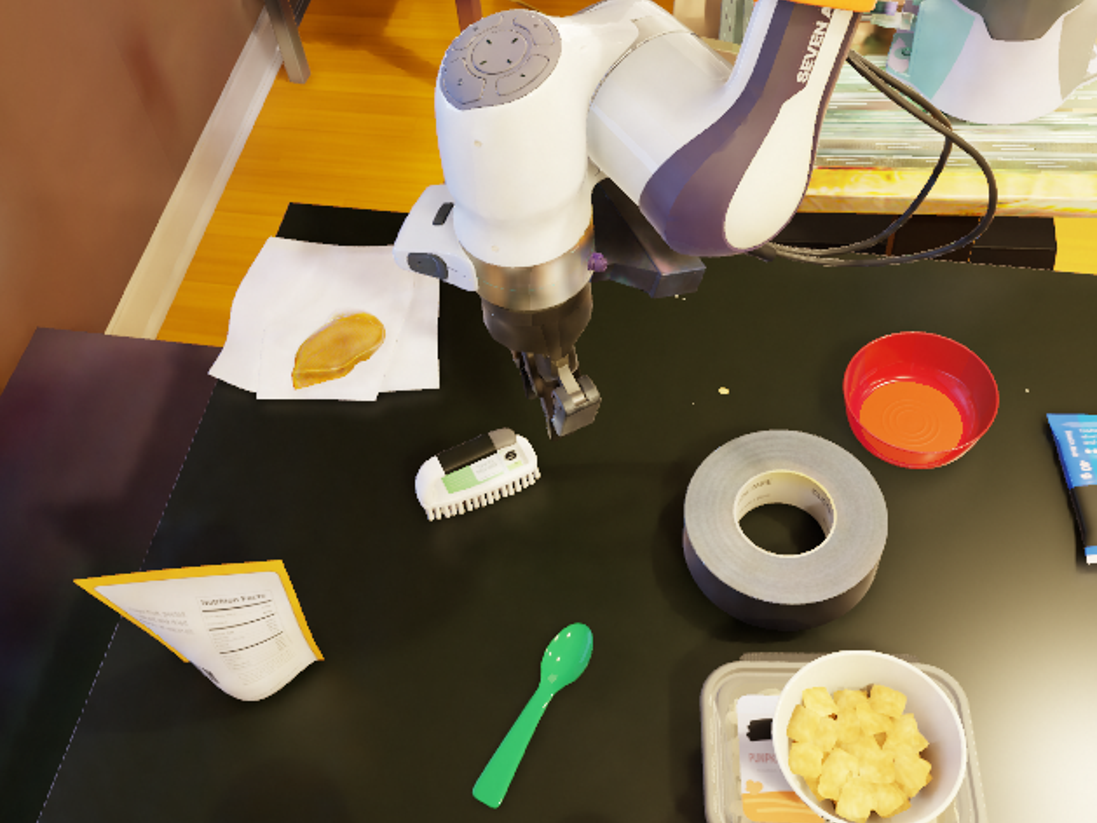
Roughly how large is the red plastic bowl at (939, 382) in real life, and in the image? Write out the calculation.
Actual size ~ 12.1 cm
Edges: (845, 400), (998, 400)
Size in the image = 998 - 845 = 153 px
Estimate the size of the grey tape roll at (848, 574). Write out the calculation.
Actual size ~ 15.3 cm
Edges: (684, 530), (887, 530)
Size in the image = 887 - 684 = 203 px
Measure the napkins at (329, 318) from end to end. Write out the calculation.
Actual size ~ 20.3 cm
Edges: (230, 317), (437, 321)
Size in the image = sqrt((437 - 230)**2 + (321 - 317)**2) = 207 px
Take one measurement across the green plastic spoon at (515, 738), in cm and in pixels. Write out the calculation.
Actual size ~ 15.6 cm
Edges: (477, 799), (586, 626)
Size in the image = sqrt((586 - 477)**2 + (799 - 626)**2) = 204 px
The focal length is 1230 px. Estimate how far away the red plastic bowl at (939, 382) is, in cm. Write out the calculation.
Distance = focal length * actual size / size in the image = 1230 * 12.1 / 153 = 97.3 cm
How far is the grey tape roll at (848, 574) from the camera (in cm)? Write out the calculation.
Distance = focal length * actual size / size in the image = 1230 * 15.3 / 203 = 92.7 cm
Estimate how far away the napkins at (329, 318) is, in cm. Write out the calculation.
Distance = focal length * actual size / size in the image = 1230 * 20.3 / 207 = 120.6 cm
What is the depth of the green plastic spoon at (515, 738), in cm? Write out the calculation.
Distance = focal length * actual size / size in the image = 1230 * 15.6 / 204 = 94.1 cm
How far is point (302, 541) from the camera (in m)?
1.056
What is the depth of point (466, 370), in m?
1.136
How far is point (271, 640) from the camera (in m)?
0.908
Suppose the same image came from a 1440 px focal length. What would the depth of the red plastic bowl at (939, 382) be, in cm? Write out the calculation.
Distance = focal length * actual size / size in the image = 1440 * 12.1 / 153 = 113.9 cm
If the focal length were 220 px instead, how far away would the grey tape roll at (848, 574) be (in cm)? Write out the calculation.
Distance = focal length * actual size / size in the image = 220 * 15.3 / 203 = 16.6 cm
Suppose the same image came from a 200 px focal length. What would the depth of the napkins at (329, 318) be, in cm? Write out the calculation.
Distance = focal length * actual size / size in the image = 200 * 20.3 / 207 = 19.6 cm
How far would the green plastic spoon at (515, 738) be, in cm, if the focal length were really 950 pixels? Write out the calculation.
Distance = focal length * actual size / size in the image = 950 * 15.6 / 204 = 72.6 cm
